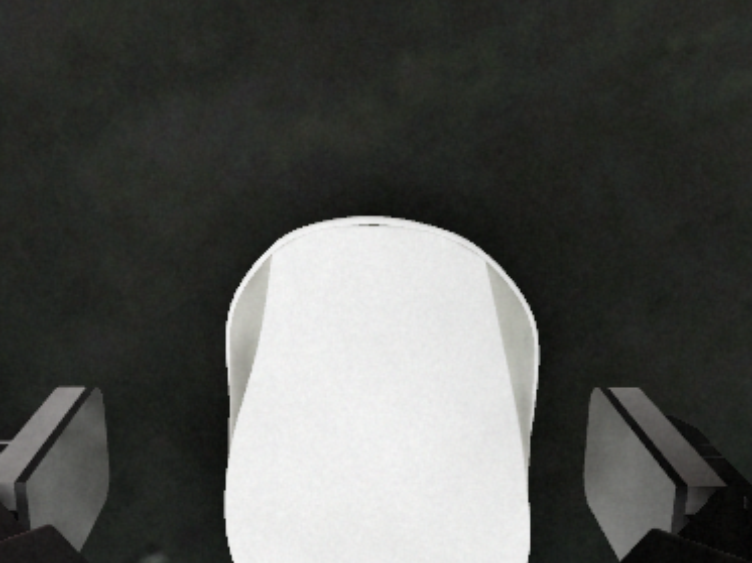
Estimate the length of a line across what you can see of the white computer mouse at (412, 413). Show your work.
Physical span: about 5.5 cm
Edges: (229, 406), (532, 418)
Span in pixels = sqrt((532 - 229)^2 + (418 - 406)^2) = 303 px
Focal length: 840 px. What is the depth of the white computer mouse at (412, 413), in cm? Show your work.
Depth = focal length * physical span / span in pixels = 840 * 5.5 / 303 = 15.2 cm
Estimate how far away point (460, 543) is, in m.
0.154
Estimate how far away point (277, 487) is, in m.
0.151
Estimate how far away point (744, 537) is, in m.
0.095
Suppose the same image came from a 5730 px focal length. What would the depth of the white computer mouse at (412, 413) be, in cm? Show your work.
Depth = focal length * physical span / span in pixels = 5730 * 5.5 / 303 = 104.0 cm
